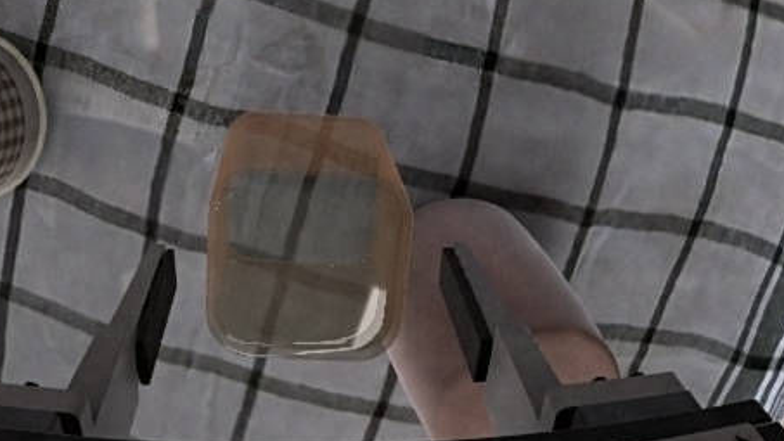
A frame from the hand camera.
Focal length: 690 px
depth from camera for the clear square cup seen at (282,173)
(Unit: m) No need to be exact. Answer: Around 0.18 metres.
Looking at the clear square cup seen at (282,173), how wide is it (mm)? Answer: Something like 55 millimetres.
